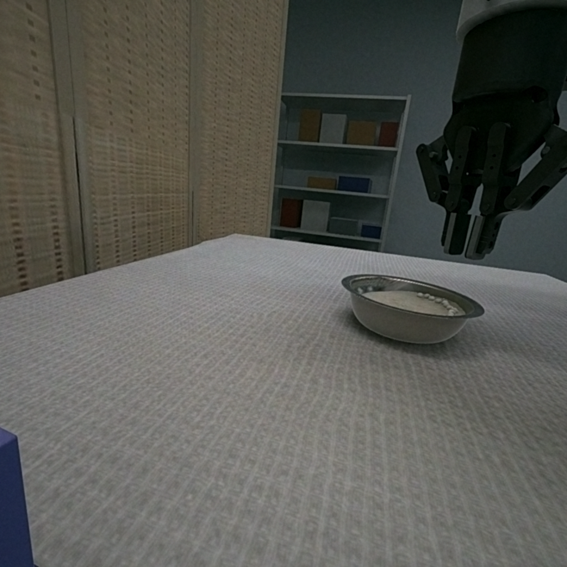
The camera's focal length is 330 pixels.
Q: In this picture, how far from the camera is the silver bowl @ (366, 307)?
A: About 30.3 cm.
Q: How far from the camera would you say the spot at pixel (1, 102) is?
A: Approximately 39.3 cm.
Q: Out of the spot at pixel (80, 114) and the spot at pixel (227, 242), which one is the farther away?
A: My answer is the spot at pixel (227, 242).
